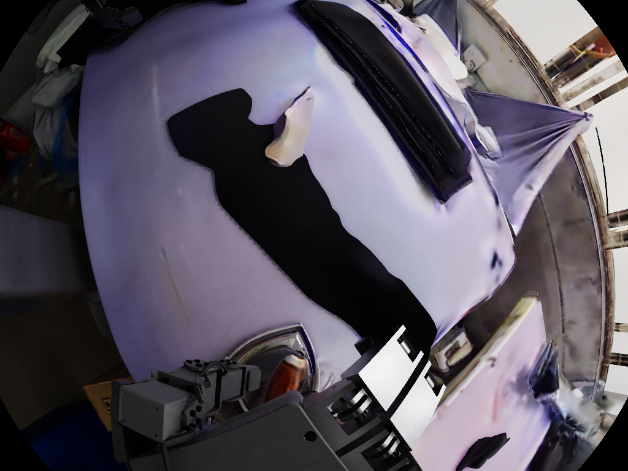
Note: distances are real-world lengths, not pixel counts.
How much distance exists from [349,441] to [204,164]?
1.251 feet

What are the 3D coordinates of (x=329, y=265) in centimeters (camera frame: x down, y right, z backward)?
(4.4, 2.2, -36.0)

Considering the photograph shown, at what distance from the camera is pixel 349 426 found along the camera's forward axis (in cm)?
8.8

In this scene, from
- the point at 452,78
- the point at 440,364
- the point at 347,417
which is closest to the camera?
the point at 347,417

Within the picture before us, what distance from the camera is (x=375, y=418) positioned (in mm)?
83

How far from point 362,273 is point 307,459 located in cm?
30.8

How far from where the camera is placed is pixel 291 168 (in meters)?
0.368

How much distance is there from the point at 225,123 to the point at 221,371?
1.190 feet

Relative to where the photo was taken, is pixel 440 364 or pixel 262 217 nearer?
pixel 262 217

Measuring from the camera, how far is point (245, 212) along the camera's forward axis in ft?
1.139

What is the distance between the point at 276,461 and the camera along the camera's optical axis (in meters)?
0.070

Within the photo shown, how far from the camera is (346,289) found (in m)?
0.360

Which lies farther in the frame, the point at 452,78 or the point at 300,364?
the point at 452,78

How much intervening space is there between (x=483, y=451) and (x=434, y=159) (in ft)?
2.416

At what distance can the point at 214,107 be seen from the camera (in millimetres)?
357

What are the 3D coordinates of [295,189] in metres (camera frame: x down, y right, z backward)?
(-0.069, -0.028, -0.365)

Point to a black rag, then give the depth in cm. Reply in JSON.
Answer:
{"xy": [484, 451], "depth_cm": 33.8}

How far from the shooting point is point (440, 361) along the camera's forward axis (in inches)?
40.75
